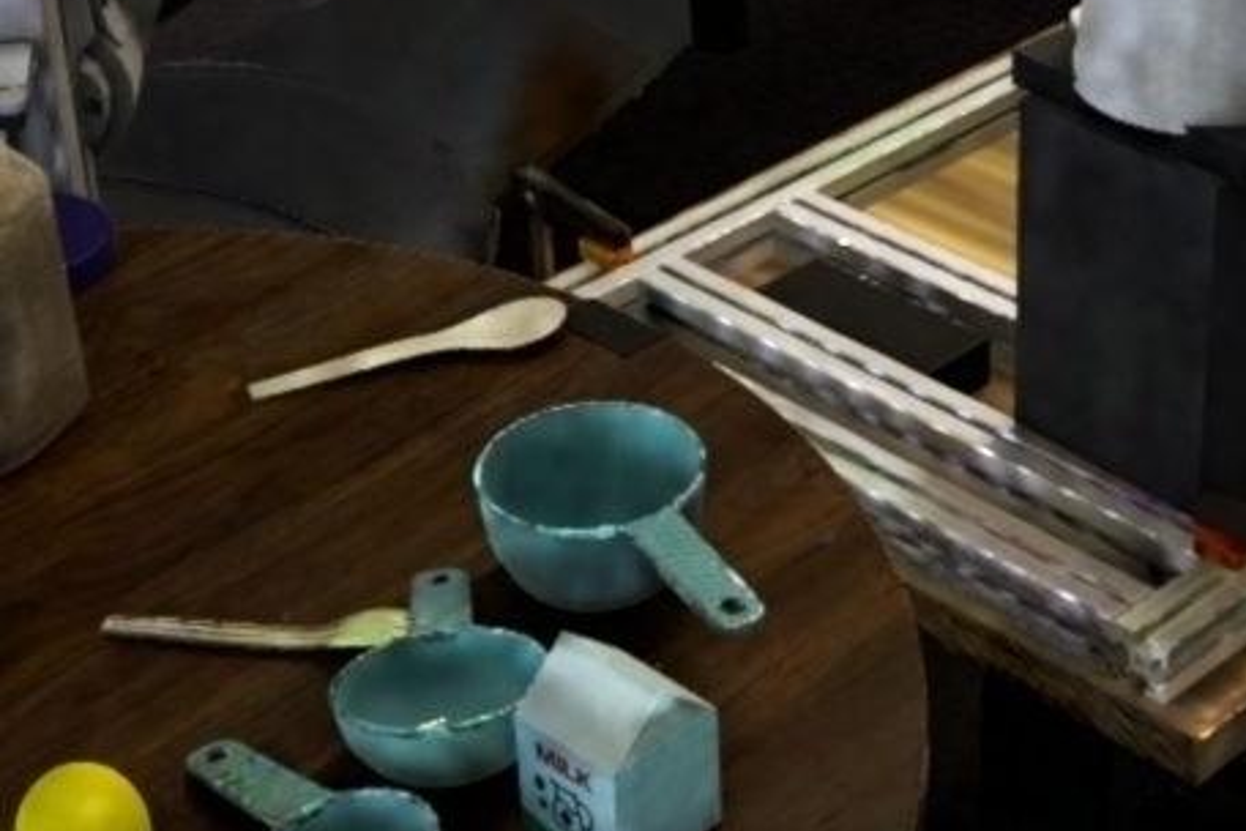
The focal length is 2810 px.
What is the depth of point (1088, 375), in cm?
155.3
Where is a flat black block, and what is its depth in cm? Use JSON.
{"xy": [957, 367], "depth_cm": 168.8}
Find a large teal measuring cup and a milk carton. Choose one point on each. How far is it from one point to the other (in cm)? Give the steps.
Large teal measuring cup: pixel (618, 520), depth ~ 116.7 cm
Milk carton: pixel (640, 769), depth ~ 97.1 cm
Offset across the image ~ 8.7 cm
Depth offset = 116.7 - 97.1 = 19.6 cm
Distance = sqrt(offset across the image**2 + depth offset**2) = sqrt(8.7**2 + 19.6**2) = 21.4 cm
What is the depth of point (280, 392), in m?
1.266
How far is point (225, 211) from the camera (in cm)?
272.7
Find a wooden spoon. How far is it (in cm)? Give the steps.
Pixel: (536, 318)
Edge pixels: (250, 390), (565, 312)
Apparent span = sqrt((565 - 250)**2 + (390 - 312)**2) = 325 px
Physical span ~ 14.8 cm
Depth = focal length * physical span / apparent span = 2810 * 14.8 / 325 = 128.0 cm
